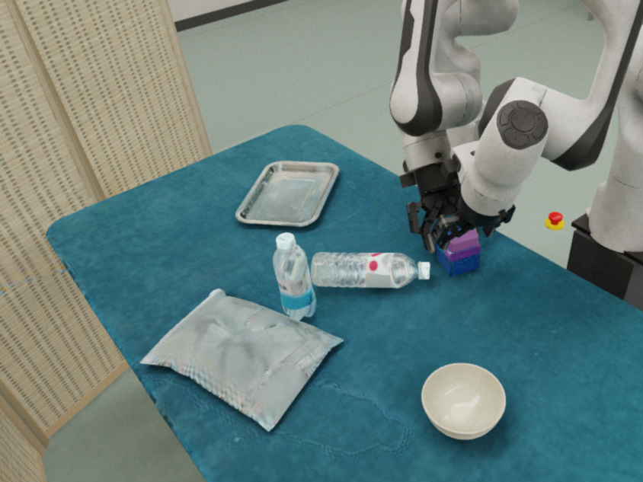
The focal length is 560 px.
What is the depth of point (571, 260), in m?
1.190
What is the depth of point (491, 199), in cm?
82.6
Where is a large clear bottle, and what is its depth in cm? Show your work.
Position in the image: (403, 272)
Opposite edges: (310, 269), (418, 270)
Size in the image = sqrt((418 - 310)^2 + (270 - 269)^2) = 108 px
Real size: about 19.5 cm
Distance from the camera = focal length * real size / size in the image = 560 * 19.5 / 108 = 101.1 cm
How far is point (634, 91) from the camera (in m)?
0.943
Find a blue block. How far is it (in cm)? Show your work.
Position in the image: (474, 262)
Opposite edges: (437, 259), (479, 267)
Size in the image = sqrt((479 - 437)^2 + (267 - 259)^2) = 43 px
Real size: about 8.3 cm
Distance from the camera = focal length * real size / size in the image = 560 * 8.3 / 43 = 108.1 cm
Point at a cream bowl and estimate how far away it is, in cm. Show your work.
Position in the image: (450, 397)
Opposite edges: (435, 371), (492, 428)
Size in the image = sqrt((492 - 435)^2 + (428 - 371)^2) = 81 px
Real size: about 12.0 cm
Distance from the camera = focal length * real size / size in the image = 560 * 12.0 / 81 = 83.0 cm
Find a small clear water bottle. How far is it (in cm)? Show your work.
Position in the image: (294, 275)
Opposite edges: (278, 285), (310, 278)
Size in the image = sqrt((310 - 278)^2 + (285 - 278)^2) = 33 px
Real size: about 5.4 cm
Distance from the camera = focal length * real size / size in the image = 560 * 5.4 / 33 = 91.6 cm
